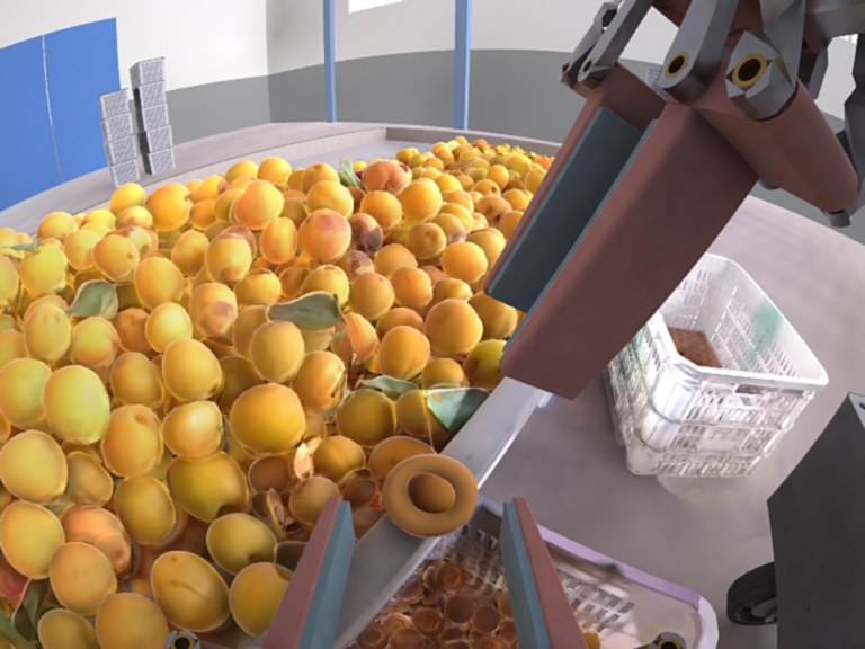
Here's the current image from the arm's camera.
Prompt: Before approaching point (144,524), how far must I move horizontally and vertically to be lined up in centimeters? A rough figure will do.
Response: 15 to the left, 4 down

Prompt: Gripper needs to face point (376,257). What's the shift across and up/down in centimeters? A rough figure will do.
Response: 4 to the left, 7 up

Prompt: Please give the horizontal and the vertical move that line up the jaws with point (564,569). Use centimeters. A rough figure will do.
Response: 13 to the right, 21 down

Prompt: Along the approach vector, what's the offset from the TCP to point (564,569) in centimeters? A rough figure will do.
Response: 14

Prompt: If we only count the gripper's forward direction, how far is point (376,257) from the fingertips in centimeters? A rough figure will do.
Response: 21

